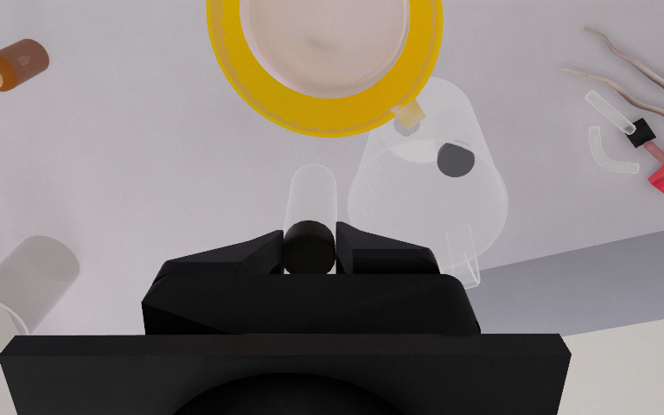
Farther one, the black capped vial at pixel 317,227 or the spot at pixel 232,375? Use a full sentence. Between the black capped vial at pixel 317,227 and the spot at pixel 232,375, the greater distance from the camera belongs to the black capped vial at pixel 317,227.
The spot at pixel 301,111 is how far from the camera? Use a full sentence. The camera is separated from the spot at pixel 301,111 by 28.8 cm.
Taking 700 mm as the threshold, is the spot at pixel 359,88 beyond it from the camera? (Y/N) N
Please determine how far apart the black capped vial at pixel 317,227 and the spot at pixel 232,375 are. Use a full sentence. The segment joining the black capped vial at pixel 317,227 and the spot at pixel 232,375 has a length of 9.6 cm.
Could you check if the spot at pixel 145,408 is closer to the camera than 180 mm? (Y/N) Y
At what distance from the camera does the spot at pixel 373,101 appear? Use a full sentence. The spot at pixel 373,101 lies at roughly 28.0 cm from the camera.
